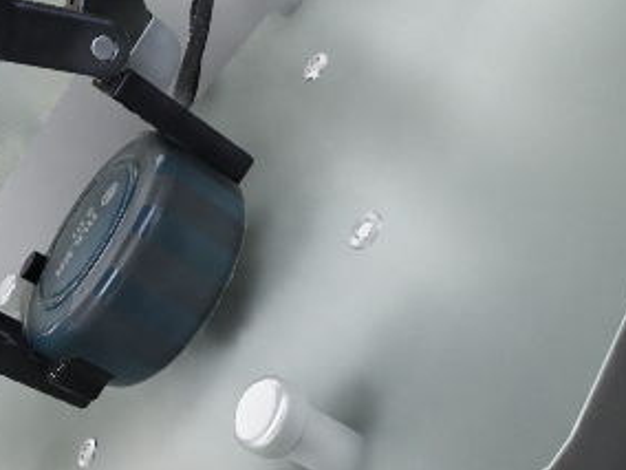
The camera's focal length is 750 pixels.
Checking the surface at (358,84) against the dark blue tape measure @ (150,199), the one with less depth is the dark blue tape measure @ (150,199).
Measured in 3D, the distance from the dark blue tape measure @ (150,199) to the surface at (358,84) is 64 mm.
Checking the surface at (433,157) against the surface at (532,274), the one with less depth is the surface at (532,274).
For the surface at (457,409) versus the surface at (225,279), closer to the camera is the surface at (457,409).
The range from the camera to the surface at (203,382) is 176 mm.
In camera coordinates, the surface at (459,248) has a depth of 138 mm.
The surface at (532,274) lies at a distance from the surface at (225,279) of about 65 mm.
